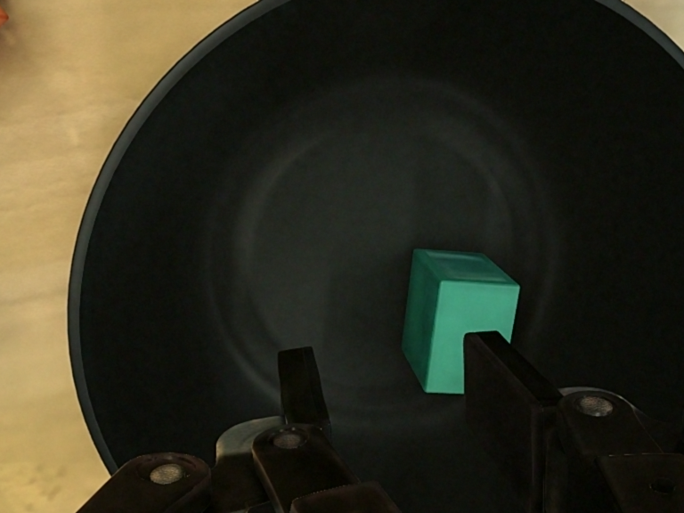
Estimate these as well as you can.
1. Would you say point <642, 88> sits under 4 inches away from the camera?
no
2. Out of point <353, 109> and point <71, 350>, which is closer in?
point <71, 350>
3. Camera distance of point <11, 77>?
about 8.4 inches
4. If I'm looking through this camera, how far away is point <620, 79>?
about 7.6 inches
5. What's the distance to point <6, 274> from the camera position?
about 9.0 inches
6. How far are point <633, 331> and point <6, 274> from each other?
about 7.5 inches
